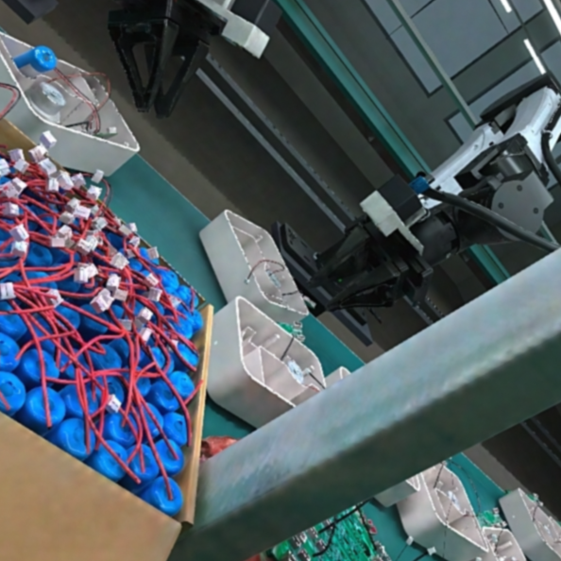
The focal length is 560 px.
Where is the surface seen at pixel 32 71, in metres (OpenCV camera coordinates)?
(-0.187, -0.159, 0.425)

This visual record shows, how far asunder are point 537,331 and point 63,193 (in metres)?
0.27

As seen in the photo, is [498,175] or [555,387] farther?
[498,175]

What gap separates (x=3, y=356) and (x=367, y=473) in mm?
160

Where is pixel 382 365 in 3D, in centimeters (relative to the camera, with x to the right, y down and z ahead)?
(4.6, 3.8, 25.1)

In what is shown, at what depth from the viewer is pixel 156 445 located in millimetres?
277

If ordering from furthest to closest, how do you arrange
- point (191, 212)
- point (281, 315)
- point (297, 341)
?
point (191, 212) > point (281, 315) > point (297, 341)

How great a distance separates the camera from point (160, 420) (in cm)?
28.6

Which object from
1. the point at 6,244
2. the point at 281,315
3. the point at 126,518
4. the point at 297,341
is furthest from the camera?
the point at 281,315

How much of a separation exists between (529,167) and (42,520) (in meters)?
0.57

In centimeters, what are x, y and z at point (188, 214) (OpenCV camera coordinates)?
(-10.4, -7.5, 63.7)

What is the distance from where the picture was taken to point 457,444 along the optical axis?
0.24 metres

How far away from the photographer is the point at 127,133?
522 millimetres

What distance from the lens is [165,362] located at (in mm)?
317

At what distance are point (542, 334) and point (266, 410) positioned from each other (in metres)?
0.29

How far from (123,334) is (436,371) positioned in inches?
6.03

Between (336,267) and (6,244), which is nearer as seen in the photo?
(6,244)

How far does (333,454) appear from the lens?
0.24m

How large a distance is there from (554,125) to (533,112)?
0.125ft

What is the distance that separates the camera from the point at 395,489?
0.57 m

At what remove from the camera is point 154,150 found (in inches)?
93.81

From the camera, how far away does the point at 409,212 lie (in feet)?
1.64
